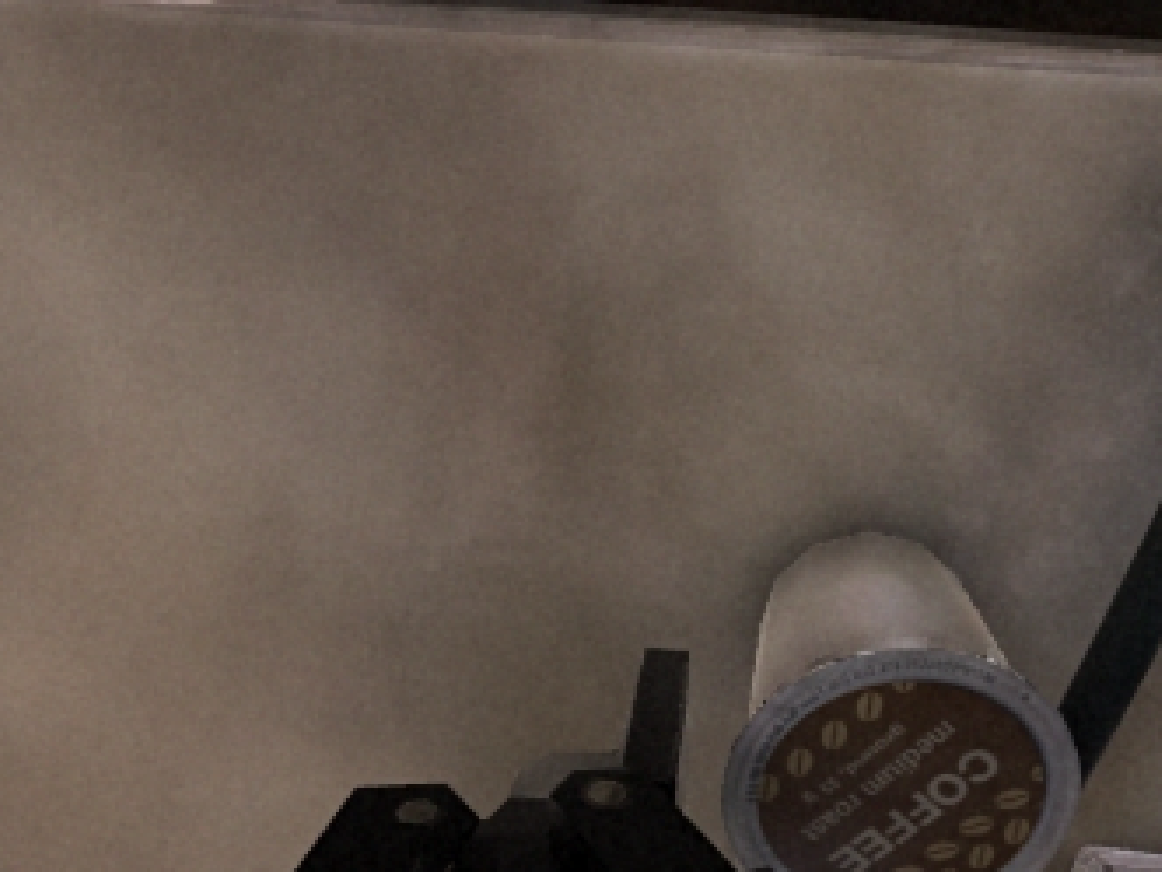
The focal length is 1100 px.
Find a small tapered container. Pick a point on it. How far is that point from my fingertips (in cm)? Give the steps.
Where the fingertips would meet: pixel (915, 712), depth ~ 16.6 cm
Small tapered container: pixel (869, 807), depth ~ 15.3 cm
Forward = object depth - fingertip depth = 15.3 - 16.6 = -1.3 cm
Right of the fingertips ~ -0.9 cm
Down from the fingertips ~ 1.0 cm
Total distance = sqrt(forward**2 + right**2 + down**2) = sqrt((-1.3)**2 + (-0.9)**2 + 1.0**2) = 1.9 cm
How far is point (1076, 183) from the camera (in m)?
0.162
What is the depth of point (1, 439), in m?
0.188
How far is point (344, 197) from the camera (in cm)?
16.8
